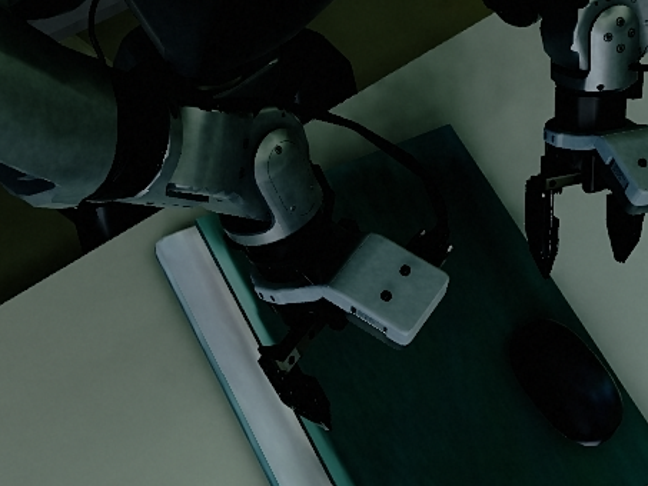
Estimate the distance that separates the point at (339, 378) and the black rounded oval block at (555, 392). In meters, please. No need to be exact.

The distance is about 0.16 metres.

How far away does the black rounded oval block at (555, 392) sit from the point where this was shot (meters)? No need to be exact.

The black rounded oval block at (555, 392) sits about 0.71 metres away.

Find the difference in distance from the camera, the point at (222, 46) versus the point at (352, 235). In meters, please. No need to be exact.

Looks like 0.13 metres.

Tell me how far into the scene the point at (572, 117) sits, measured from the camera. In meters, please. No need to be exact.

About 0.64 metres.

i need the depth for the point at (534, 149)
In meters, please. No need to be exact.

Somewhere near 0.87 metres.

Tell me the distance between the camera and the point at (150, 479). In meters, please. No need to be exact.

Its depth is about 0.66 metres.

How far is the point at (248, 39) from where the picture was taken (meters)? No need to be exact.

Approximately 0.68 metres.

how far away is the point at (248, 39) from the point at (352, 235)
In meters, please. No need to be exact.

The distance is about 0.21 metres.

